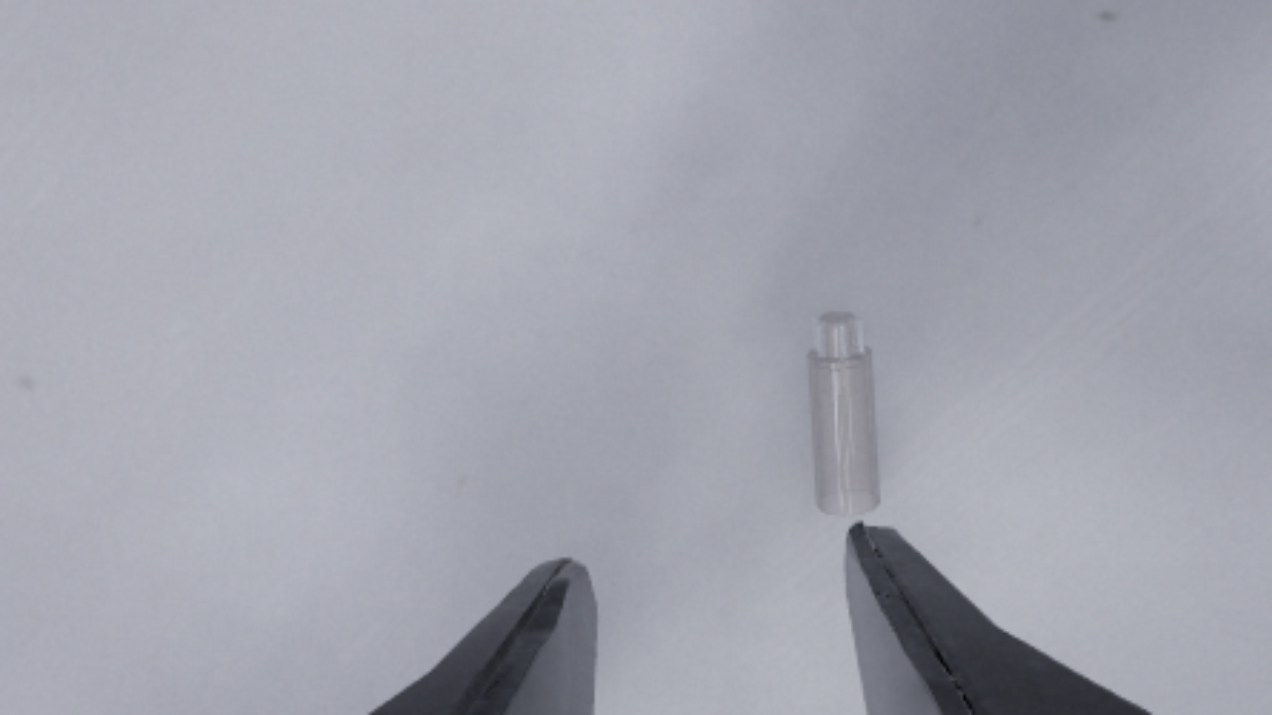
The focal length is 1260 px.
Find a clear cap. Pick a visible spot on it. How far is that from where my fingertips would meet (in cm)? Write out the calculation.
Where the fingertips would meet: at (714, 526), depth ≈ 14.3 cm
Clear cap: at (838, 416), depth ≈ 18.9 cm
Ahead = object depth - fingertip depth = 18.9 - 14.3 = 4.6 cm
Right of the fingertips ≈ 1.7 cm
Down from the fingertips ≈ -1.1 cm
Total distance = √(ahead² + right² + down²) = √(4.6² + 1.7² + (-1.1)²) = 5.0 cm
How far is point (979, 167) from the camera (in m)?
0.186
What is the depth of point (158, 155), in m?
0.193
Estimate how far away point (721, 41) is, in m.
0.183
